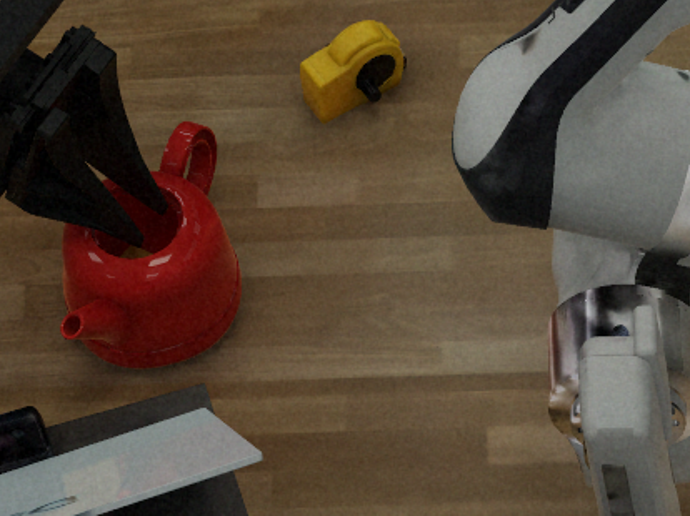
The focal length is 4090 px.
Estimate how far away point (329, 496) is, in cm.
245.1
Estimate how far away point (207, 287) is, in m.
2.493
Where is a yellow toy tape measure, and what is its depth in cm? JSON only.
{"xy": [350, 64], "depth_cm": 260.1}
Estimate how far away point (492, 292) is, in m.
2.530
